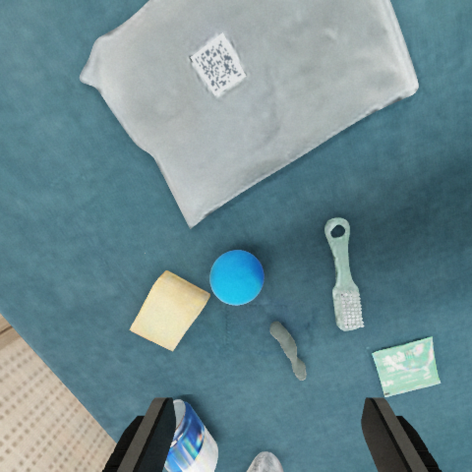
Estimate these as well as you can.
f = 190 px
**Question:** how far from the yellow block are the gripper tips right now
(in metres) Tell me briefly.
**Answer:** My estimate: 0.196 metres.

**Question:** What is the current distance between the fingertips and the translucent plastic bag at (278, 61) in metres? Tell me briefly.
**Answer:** Around 0.255 metres, I'd say.

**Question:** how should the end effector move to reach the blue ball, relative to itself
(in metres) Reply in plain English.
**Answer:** Should be 0.032 metres to the left, 0.013 metres up and 0.116 metres forward.

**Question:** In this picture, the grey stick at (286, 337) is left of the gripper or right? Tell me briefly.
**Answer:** Right, no doubt.

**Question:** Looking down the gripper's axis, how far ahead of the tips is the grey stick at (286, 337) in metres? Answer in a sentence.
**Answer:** The grey stick at (286, 337) is 0.153 metres ahead.

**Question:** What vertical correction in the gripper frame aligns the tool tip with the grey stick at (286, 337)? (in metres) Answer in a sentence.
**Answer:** The TCP, moving up or down in gripper coordinates to center on the grey stick at (286, 337), needs to go 0.109 metres down.

